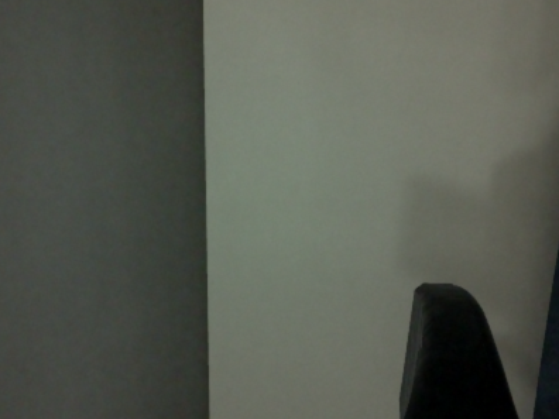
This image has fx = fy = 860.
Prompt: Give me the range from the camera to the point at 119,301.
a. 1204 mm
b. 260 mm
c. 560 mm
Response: b

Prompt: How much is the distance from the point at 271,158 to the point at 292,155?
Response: 5 mm

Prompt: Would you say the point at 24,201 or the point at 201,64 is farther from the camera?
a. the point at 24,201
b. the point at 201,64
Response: b

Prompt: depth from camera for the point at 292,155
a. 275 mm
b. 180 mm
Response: b

